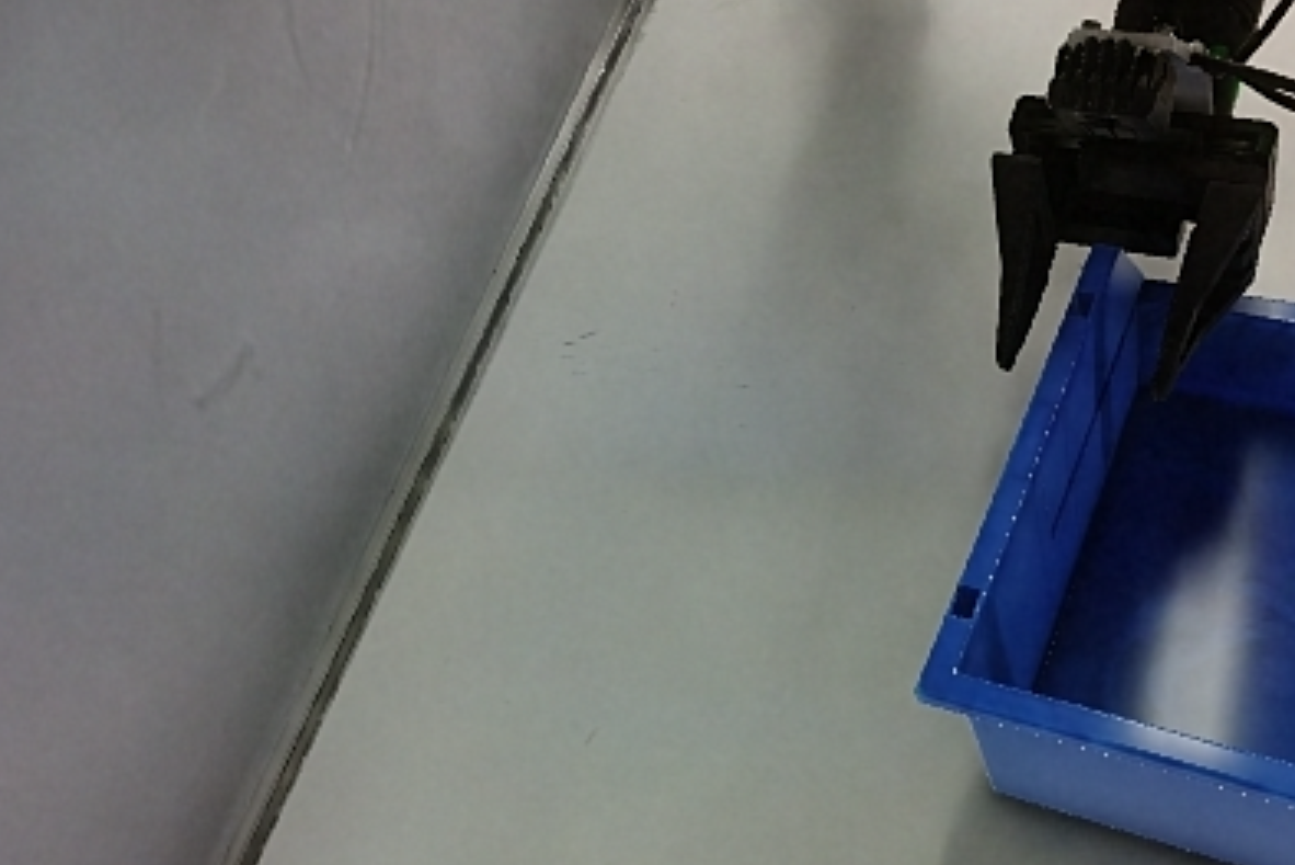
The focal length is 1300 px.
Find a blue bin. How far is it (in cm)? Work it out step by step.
Location: (1198, 649)
Edges: (1139, 835), (1261, 296)
Span in pixels = √((1261 - 1139)² + (835 - 296)²) = 553 px
Physical span ≈ 23.2 cm
Depth = focal length · physical span / span in pixels = 1300 · 23.2 / 553 = 54.5 cm
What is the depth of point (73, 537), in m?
0.53
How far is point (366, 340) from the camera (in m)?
0.69
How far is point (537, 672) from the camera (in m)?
0.61
